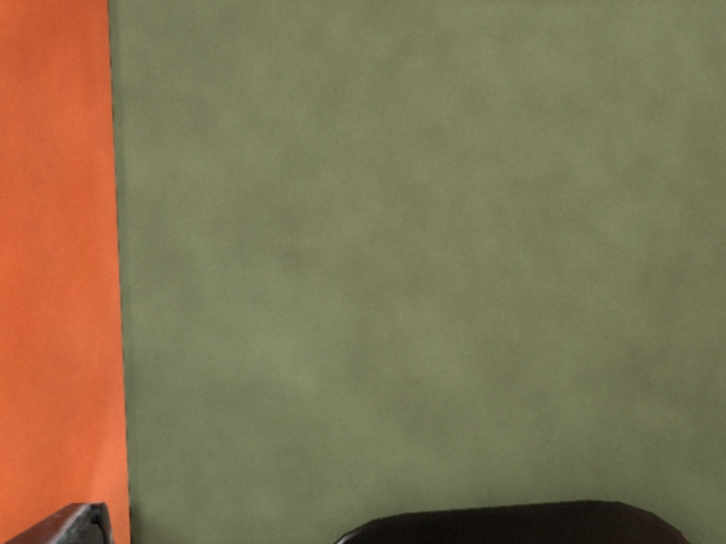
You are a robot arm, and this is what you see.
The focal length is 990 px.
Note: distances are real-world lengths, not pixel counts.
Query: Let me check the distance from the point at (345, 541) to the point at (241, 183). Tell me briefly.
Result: Estimated: 3.7 cm.
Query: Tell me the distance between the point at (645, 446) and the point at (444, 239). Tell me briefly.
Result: roughly 2.9 cm
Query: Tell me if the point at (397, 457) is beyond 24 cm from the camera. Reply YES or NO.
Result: NO.
